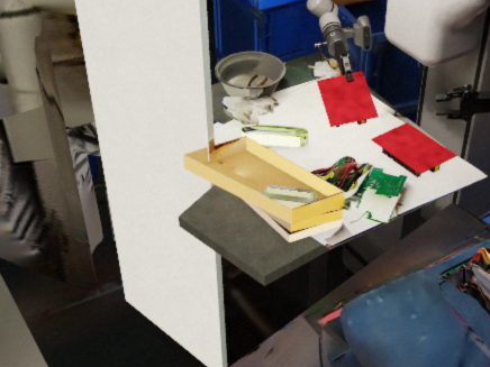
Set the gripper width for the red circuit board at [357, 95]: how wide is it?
Looks like 12 cm.
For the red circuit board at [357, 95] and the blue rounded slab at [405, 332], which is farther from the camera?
The red circuit board lies farther out.
